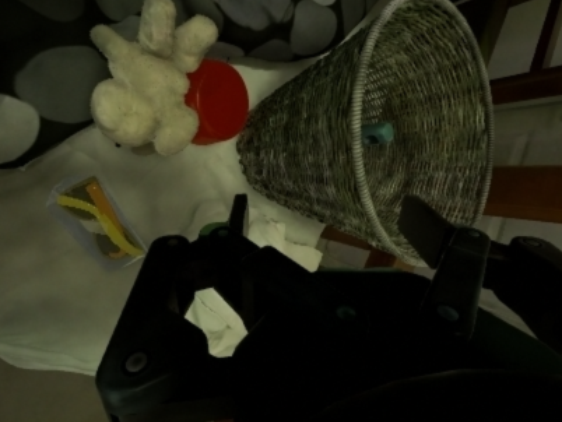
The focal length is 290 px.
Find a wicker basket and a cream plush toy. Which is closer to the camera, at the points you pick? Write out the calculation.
Wicker basket: at (336, 111), depth: about 24.7 cm
Cream plush toy: at (137, 102), depth: about 31.2 cm
Compare the depths: 24.7 < 31.2
Closer to the camera: wicker basket
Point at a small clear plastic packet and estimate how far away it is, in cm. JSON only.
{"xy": [84, 196], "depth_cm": 30.3}
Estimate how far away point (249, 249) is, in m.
0.10
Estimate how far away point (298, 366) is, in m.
0.07
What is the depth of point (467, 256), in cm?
9.4
